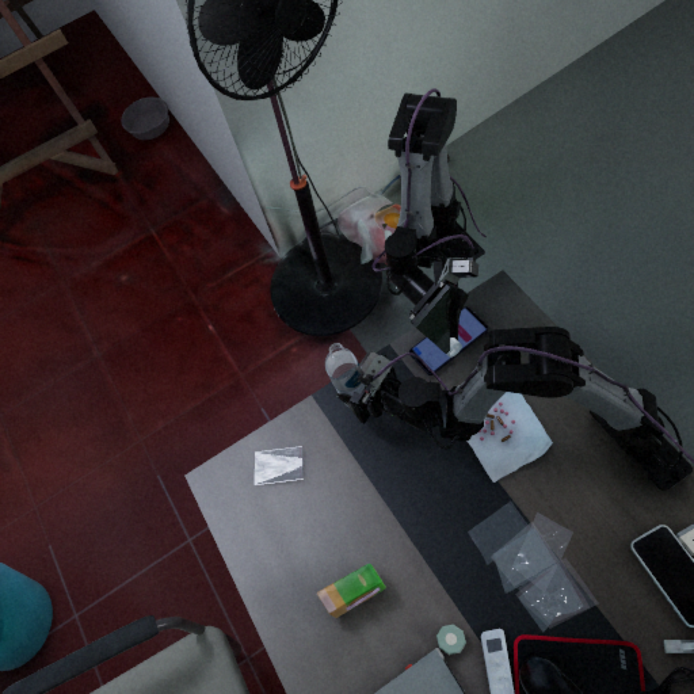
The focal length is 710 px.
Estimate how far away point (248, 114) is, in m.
2.08
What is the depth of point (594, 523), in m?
1.28
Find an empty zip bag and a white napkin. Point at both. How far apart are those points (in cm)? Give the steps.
Empty zip bag: pixel (534, 598), depth ~ 123.5 cm
White napkin: pixel (510, 456), depth ~ 136.4 cm
Difference in the image plane ~ 22.8 cm
Depth difference = 136.4 - 123.5 = 12.9 cm
Total distance = sqrt(difference in the image plane**2 + depth difference**2) = sqrt(22.8**2 + 12.9**2) = 26.2 cm
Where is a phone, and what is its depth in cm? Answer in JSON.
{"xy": [662, 564], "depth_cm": 122.3}
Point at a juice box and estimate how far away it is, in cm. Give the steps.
Pixel: (347, 586)
Edges: (324, 606), (377, 575)
Apparent size = sqrt((377 - 324)**2 + (606 - 575)**2) = 61 px
Real size ~ 10.6 cm
Depth = focal length * real size / apparent size = 710 * 10.6 / 61 = 123.4 cm
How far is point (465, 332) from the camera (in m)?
1.49
